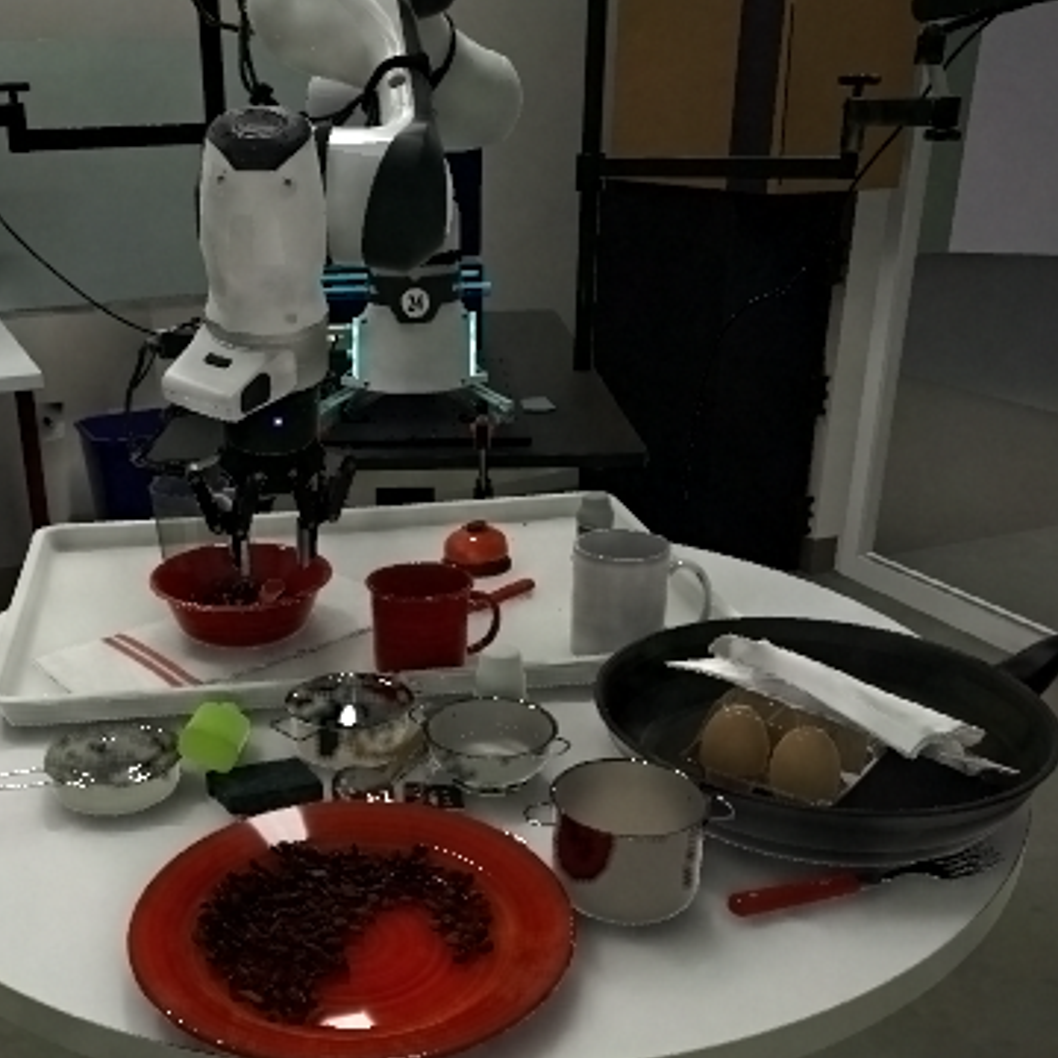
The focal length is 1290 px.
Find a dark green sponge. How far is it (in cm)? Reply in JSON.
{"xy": [263, 777], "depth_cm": 92.3}
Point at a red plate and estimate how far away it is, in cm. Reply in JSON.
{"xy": [407, 994], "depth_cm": 72.0}
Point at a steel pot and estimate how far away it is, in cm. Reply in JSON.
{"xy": [392, 739], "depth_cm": 96.0}
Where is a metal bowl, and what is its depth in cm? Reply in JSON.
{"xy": [471, 745], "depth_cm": 96.7}
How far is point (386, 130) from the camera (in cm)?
93.6
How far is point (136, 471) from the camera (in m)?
2.983
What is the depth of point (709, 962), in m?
0.743
